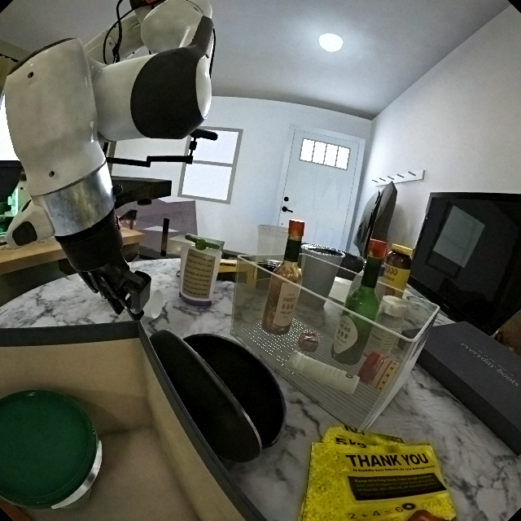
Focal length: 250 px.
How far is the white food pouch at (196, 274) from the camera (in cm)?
46.3
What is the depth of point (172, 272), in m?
0.591
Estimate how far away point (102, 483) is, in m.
0.104
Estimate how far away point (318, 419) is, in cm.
22.3
